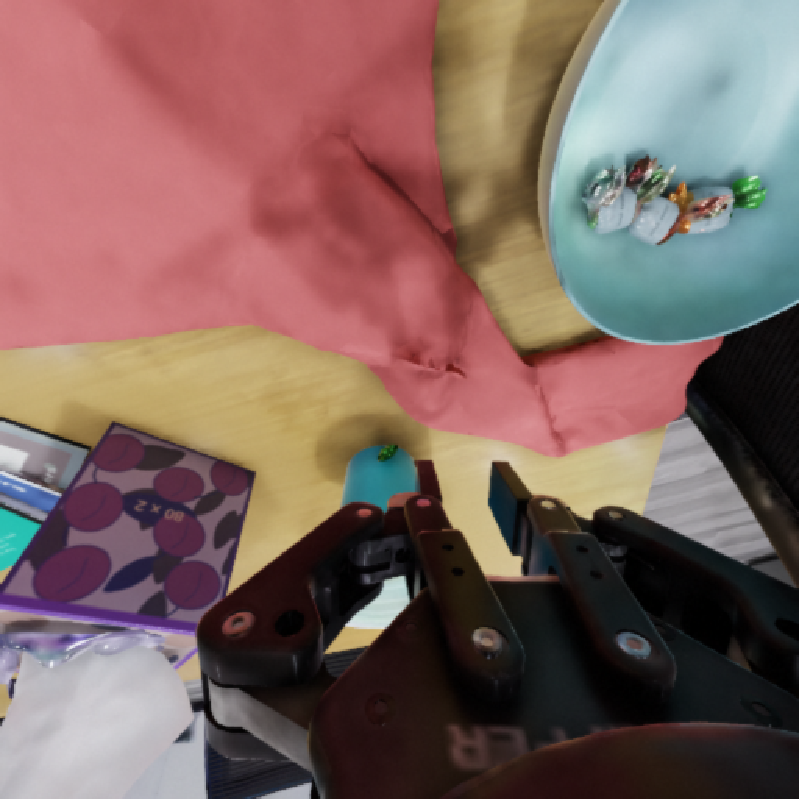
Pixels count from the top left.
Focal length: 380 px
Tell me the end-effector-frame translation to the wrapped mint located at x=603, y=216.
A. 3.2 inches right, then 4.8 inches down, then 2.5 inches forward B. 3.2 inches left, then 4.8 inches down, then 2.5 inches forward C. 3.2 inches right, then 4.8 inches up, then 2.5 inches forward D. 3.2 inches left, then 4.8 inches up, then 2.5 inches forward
C. 3.2 inches right, then 4.8 inches up, then 2.5 inches forward

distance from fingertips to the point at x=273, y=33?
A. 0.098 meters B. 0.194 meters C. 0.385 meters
B. 0.194 meters

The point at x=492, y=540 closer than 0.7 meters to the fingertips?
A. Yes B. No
A. Yes

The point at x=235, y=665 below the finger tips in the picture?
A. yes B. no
A. yes

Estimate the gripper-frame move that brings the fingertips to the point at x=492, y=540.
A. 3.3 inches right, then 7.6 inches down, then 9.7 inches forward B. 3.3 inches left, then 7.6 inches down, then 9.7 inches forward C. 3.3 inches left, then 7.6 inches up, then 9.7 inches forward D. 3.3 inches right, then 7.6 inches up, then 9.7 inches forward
A. 3.3 inches right, then 7.6 inches down, then 9.7 inches forward

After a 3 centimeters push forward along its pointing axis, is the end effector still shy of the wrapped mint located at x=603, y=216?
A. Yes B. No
A. Yes

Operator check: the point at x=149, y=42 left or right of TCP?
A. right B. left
B. left

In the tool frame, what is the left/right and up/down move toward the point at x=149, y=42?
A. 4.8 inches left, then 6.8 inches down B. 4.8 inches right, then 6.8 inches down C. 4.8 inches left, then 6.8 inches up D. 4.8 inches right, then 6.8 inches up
C. 4.8 inches left, then 6.8 inches up

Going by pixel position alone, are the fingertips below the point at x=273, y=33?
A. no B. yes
B. yes

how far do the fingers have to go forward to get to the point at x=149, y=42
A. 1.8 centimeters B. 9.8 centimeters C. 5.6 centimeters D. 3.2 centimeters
A. 1.8 centimeters

